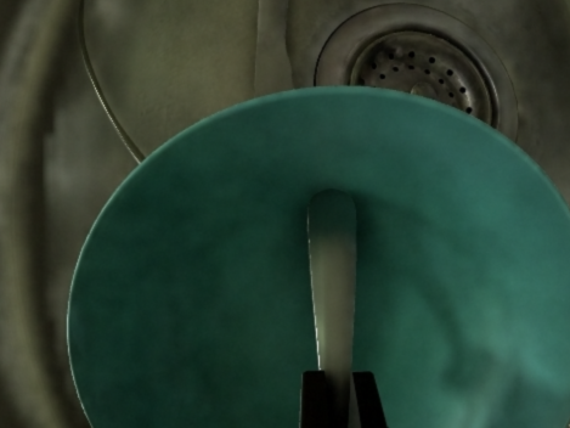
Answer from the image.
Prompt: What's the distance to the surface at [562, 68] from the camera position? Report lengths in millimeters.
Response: Relative to the camera, the surface at [562, 68] sits at a depth of 102 mm.

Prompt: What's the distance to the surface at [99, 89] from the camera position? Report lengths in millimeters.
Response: Relative to the camera, the surface at [99, 89] sits at a depth of 141 mm.

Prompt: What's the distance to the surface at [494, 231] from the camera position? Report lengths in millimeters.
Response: Relative to the camera, the surface at [494, 231] sits at a depth of 84 mm.

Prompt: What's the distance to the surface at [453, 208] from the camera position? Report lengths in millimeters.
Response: Relative to the camera, the surface at [453, 208] sits at a depth of 92 mm.

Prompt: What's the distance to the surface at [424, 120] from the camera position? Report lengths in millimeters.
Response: Relative to the camera, the surface at [424, 120] sits at a depth of 64 mm.

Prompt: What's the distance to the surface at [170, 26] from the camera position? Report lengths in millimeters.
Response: Relative to the camera, the surface at [170, 26] sits at a depth of 136 mm.

